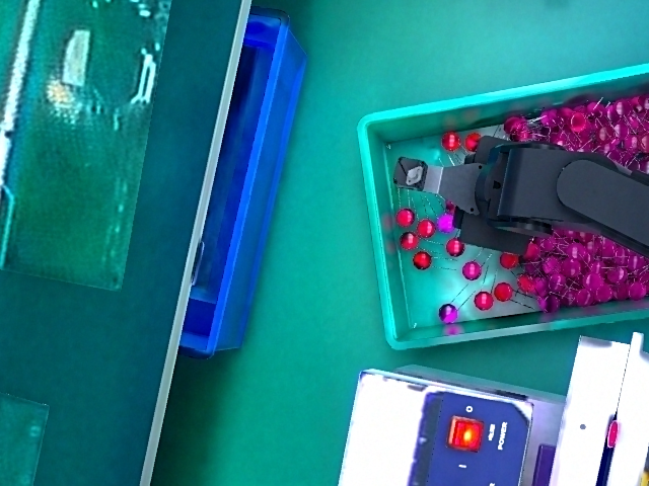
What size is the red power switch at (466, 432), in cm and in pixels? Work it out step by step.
Actual size ≈ 1.8 cm
Opposite edges: (464, 447), (469, 422)
Size in the image = sqrt((469 - 464)^2 + (447 - 422)^2) = 25 px
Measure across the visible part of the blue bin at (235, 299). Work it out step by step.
Actual size ≈ 34.2 cm
Opposite edges: (209, 358), (283, 11)
Size in the image = sqrt((283 - 209)^2 + (358 - 11)^2) = 355 px
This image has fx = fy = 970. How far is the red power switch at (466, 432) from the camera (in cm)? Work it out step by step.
Distance = focal length * actual size / size in the image = 970 * 1.8 / 25 = 69.8 cm
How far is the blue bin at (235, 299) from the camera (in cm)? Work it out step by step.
Distance = focal length * actual size / size in the image = 970 * 34.2 / 355 = 93.4 cm
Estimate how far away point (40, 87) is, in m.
0.788
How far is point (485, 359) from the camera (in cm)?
99.6
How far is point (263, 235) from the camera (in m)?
1.038
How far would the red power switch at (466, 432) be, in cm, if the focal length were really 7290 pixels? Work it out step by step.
Distance = focal length * actual size / size in the image = 7290 * 1.8 / 25 = 524.9 cm
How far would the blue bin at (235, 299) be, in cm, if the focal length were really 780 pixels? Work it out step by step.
Distance = focal length * actual size / size in the image = 780 * 34.2 / 355 = 75.1 cm
